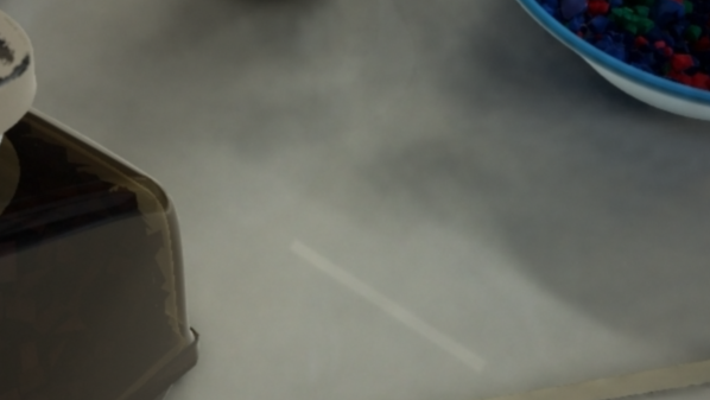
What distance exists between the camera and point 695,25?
0.228 metres

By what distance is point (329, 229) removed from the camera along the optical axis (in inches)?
10.45

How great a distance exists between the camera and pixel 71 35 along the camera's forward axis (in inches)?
12.70

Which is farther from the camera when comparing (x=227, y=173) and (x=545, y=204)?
(x=227, y=173)

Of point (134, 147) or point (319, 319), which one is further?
point (134, 147)

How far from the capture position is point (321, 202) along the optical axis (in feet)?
0.885

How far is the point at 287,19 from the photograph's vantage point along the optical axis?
300mm

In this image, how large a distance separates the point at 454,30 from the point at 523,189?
6.9 centimetres

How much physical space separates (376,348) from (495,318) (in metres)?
0.040

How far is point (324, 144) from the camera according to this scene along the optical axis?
0.910 ft

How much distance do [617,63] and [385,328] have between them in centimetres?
11.4

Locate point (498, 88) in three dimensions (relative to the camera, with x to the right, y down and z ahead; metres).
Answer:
(0.052, -0.041, 0.268)

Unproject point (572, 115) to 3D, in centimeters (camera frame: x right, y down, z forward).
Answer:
(7.7, -3.0, 25.8)

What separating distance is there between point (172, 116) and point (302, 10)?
0.067 metres

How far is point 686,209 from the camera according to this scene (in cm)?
23.9

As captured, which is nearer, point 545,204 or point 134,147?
point 545,204

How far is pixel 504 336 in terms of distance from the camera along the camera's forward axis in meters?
0.239

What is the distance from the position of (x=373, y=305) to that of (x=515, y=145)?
7.5 cm

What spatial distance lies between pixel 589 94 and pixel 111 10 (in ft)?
0.667

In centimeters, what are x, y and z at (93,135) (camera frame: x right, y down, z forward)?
(-10.6, -2.6, 30.3)

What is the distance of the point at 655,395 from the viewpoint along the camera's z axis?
0.733 feet
